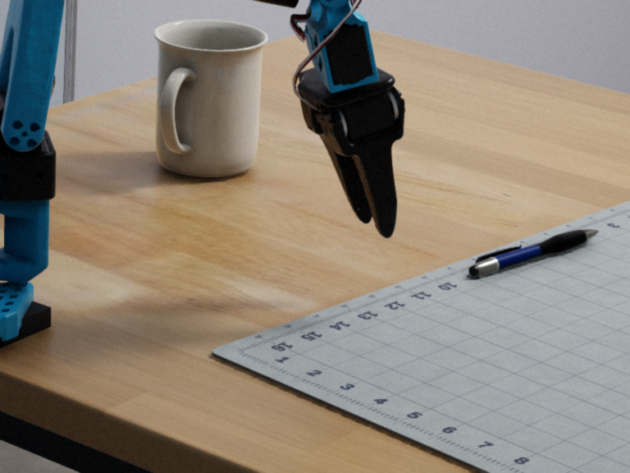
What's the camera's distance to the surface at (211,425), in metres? 1.32 metres
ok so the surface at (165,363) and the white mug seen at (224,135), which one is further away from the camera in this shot the white mug seen at (224,135)
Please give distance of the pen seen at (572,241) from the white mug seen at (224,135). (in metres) 0.26 metres
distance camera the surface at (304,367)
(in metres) 1.39 metres
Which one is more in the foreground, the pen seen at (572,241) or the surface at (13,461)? the pen seen at (572,241)
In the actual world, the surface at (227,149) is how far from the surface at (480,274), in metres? 0.24 metres
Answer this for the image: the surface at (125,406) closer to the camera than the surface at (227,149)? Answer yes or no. yes
